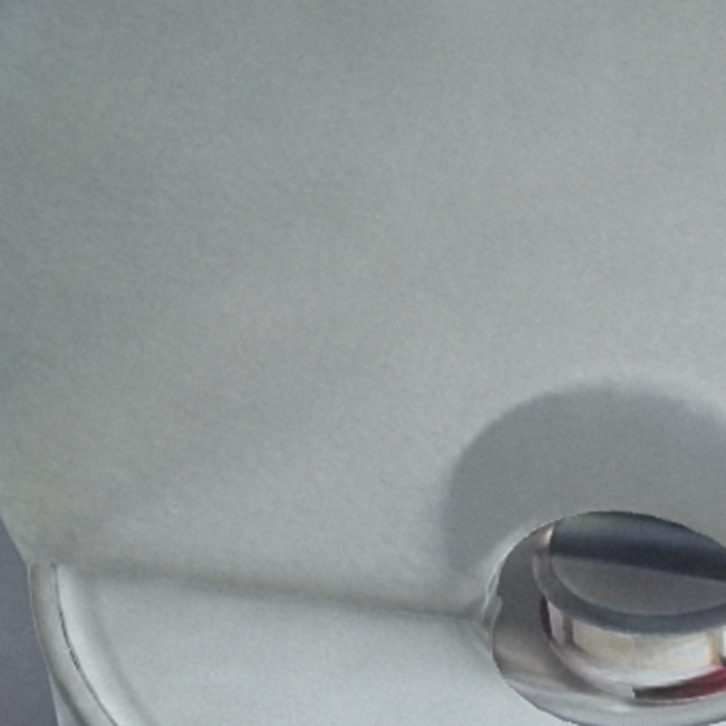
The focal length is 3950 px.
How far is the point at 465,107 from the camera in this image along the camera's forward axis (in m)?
0.83

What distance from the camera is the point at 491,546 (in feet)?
2.93

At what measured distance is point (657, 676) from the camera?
87.4cm

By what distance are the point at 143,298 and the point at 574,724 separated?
0.450ft

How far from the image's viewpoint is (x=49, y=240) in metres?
0.90

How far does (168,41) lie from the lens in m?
0.86

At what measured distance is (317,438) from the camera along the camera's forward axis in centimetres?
89.6

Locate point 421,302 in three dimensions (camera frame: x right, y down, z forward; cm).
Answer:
(1.3, -1.3, 86.5)

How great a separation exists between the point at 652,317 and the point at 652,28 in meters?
0.07

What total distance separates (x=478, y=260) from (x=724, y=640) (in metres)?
0.10

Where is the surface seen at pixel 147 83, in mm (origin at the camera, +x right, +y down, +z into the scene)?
(-47, -61, 864)

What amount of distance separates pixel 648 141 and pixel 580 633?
0.12 m

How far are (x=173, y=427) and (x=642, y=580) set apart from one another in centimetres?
11.6

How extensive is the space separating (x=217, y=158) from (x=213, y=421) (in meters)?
0.07

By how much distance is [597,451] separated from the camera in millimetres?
867

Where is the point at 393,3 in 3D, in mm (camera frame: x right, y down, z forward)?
(6, -75, 829)

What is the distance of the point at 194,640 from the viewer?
0.92 metres

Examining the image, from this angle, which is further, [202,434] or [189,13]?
[202,434]

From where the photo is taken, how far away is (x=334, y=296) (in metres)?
0.87
